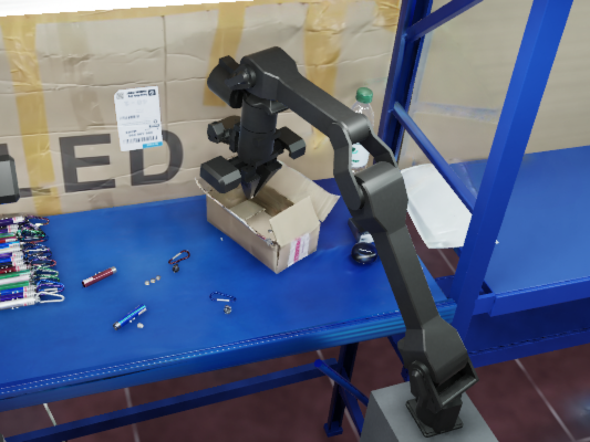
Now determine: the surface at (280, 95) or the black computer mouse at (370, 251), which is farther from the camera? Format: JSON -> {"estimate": "black computer mouse at (370, 251)"}
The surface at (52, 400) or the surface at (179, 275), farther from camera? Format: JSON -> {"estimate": "surface at (179, 275)"}
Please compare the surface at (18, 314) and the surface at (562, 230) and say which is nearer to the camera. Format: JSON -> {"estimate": "surface at (18, 314)"}
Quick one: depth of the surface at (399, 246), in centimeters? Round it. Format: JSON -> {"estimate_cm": 105}
